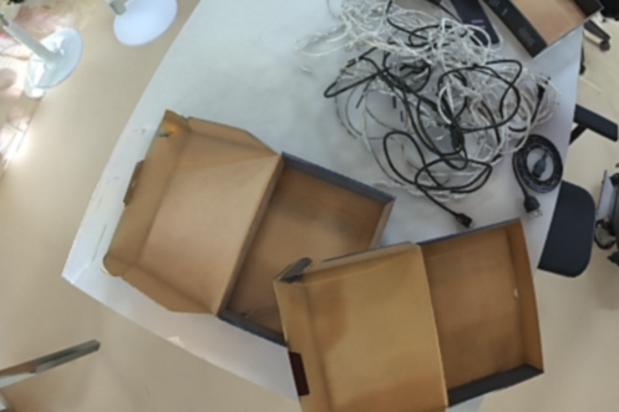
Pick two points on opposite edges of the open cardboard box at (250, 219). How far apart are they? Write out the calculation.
True size ≈ 33.4 cm
Opposite edges: (209, 313), (279, 153)
Apparent size = sqrt((279 - 209)^2 + (313 - 153)^2) = 175 px
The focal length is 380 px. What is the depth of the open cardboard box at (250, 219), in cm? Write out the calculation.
Distance from the camera = focal length * true size / apparent size = 380 * 33.4 / 175 = 72.5 cm
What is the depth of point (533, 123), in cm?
76.4
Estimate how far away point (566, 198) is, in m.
1.07
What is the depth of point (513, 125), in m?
0.79
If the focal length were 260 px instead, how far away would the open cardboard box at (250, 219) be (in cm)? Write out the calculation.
Distance from the camera = focal length * true size / apparent size = 260 * 33.4 / 175 = 49.6 cm
